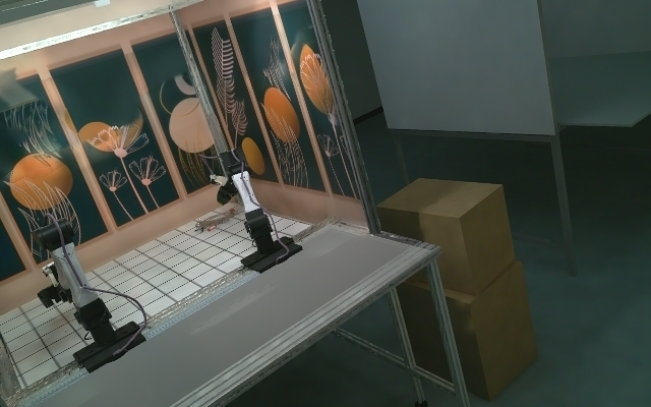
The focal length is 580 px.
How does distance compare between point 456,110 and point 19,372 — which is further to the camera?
point 456,110

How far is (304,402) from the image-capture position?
8.231ft

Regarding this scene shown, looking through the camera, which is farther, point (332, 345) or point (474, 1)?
point (332, 345)

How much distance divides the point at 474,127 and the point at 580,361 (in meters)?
1.20

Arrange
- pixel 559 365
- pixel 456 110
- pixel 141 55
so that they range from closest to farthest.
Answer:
pixel 559 365, pixel 141 55, pixel 456 110

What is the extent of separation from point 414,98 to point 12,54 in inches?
75.49

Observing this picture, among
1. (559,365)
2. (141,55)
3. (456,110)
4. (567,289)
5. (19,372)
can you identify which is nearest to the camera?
(19,372)

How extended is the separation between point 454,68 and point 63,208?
1.90 metres

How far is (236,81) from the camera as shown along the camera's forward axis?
2.41m

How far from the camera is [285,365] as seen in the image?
2794 mm

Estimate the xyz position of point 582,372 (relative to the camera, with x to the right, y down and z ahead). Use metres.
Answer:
(0.989, 0.652, 2.225)

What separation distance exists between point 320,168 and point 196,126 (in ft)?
2.68

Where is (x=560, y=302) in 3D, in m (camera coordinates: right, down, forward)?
(1.085, 0.457, 2.661)

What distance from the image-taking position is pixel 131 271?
232.3 cm

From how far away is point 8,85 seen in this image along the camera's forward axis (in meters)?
2.22

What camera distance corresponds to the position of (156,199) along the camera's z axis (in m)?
2.63

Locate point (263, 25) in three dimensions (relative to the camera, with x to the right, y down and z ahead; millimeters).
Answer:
(-220, -634, 2064)

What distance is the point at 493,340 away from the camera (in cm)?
217.4

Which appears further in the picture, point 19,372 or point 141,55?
point 141,55

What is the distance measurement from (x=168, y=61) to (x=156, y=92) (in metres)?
0.15

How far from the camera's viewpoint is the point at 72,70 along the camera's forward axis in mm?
2351

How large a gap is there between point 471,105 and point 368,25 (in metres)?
0.76

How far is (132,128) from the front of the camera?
8.283 ft
